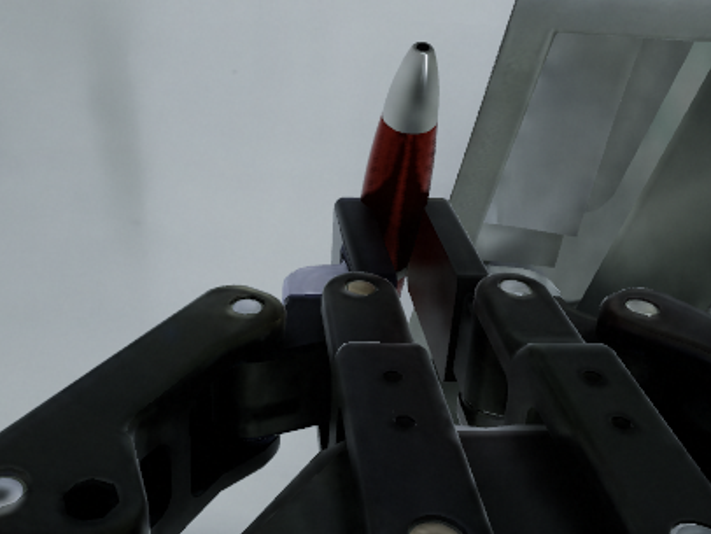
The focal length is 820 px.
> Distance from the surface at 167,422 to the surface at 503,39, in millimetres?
Approximately 220 millimetres
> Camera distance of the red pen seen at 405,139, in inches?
Approximately 5.9 inches
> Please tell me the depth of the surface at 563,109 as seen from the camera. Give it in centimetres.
Approximately 52.0 centimetres
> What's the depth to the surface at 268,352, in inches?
Approximately 4.8 inches
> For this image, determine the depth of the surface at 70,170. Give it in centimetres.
Approximately 31.5 centimetres
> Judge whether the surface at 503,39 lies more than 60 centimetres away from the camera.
No
